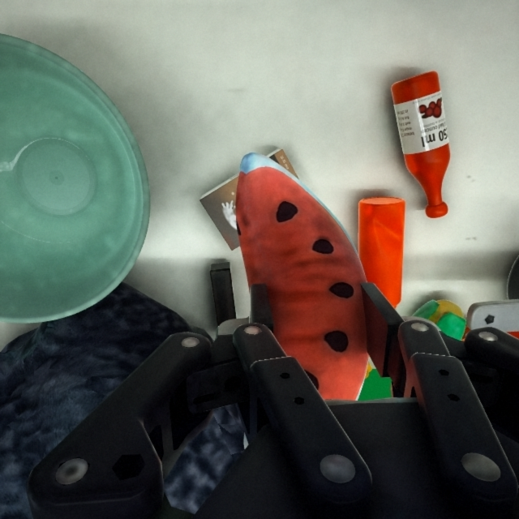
In the eye-in-hand camera, the up/down gap between the gripper's aim and the red toy ketchup bottle is 56 millimeters up.
The small black bar is located 174 millimeters from the end effector's fingertips.
Relative to the jaws, the side-to-side position of the red toy ketchup bottle is 107 millimeters right.
The approach-axis offset between the TCP and the red toy ketchup bottle is 151 millimeters.
